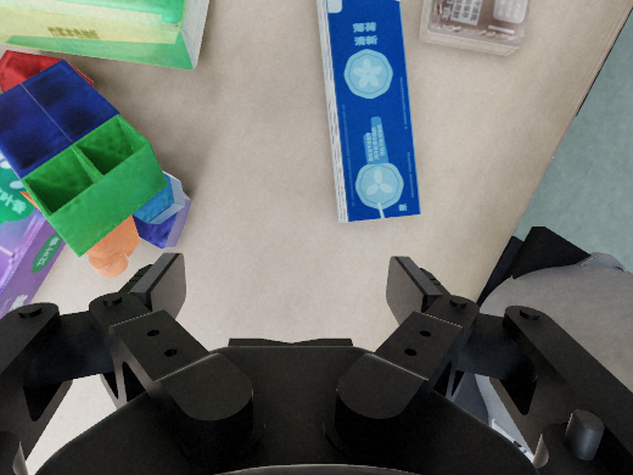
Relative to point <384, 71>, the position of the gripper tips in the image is lower.
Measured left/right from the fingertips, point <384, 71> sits 72 mm right.
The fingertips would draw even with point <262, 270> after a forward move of 130 mm.
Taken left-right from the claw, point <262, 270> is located 21 mm left.
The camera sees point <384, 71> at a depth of 257 mm.
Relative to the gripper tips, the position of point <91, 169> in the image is higher.
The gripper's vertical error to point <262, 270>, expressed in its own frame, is 59 mm down.
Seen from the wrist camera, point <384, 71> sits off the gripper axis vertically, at 95 mm up.
